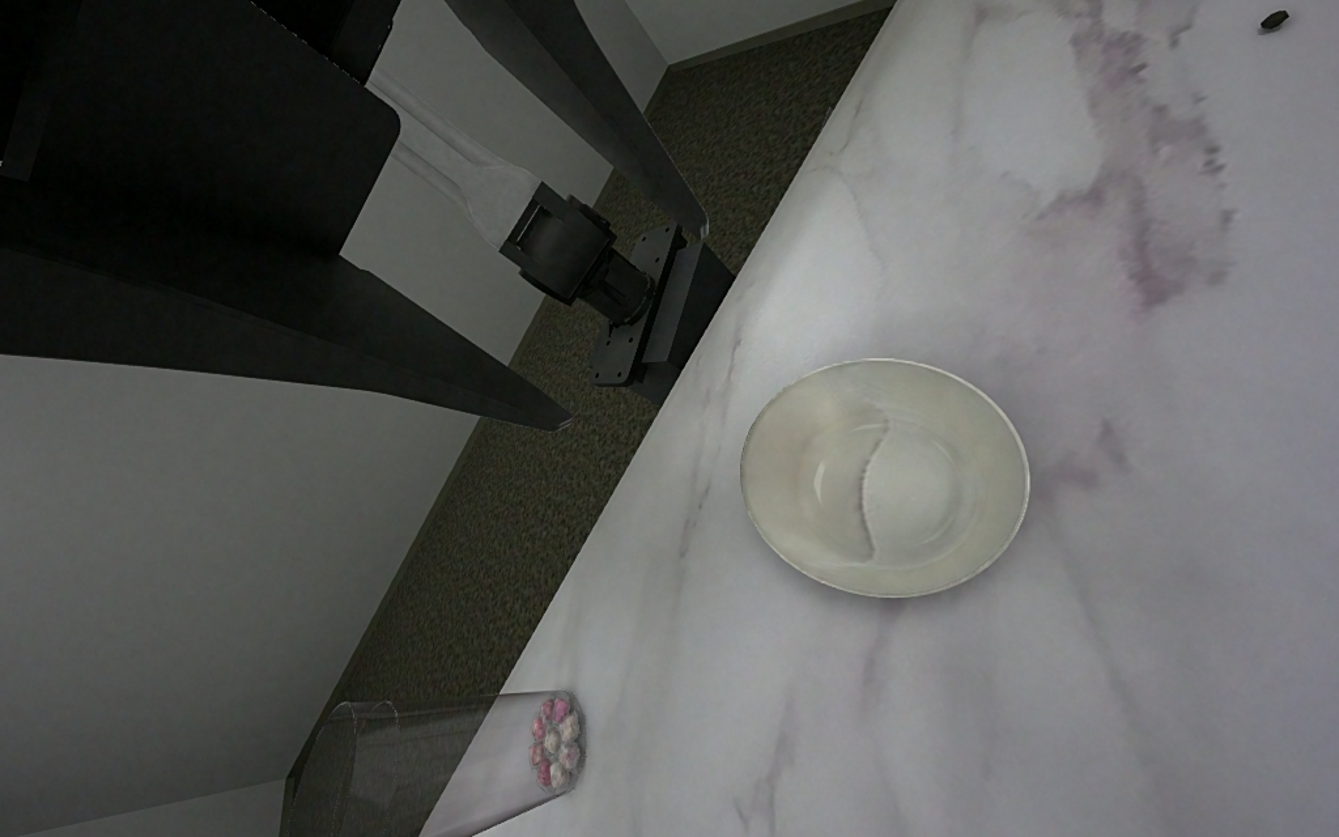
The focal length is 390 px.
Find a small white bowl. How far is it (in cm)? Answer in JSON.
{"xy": [906, 461], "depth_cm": 21.5}
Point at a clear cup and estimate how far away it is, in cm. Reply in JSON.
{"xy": [370, 753], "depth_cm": 20.0}
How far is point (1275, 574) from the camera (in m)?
0.133
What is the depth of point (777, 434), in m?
0.237
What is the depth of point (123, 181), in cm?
6.8
